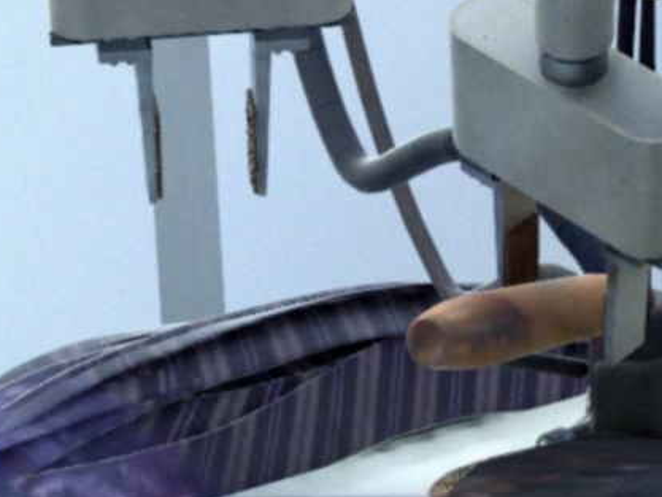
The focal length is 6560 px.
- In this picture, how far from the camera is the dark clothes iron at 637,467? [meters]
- 3.47 m
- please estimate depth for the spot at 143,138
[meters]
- 3.26 m
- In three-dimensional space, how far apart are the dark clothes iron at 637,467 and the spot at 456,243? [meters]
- 1.82 m
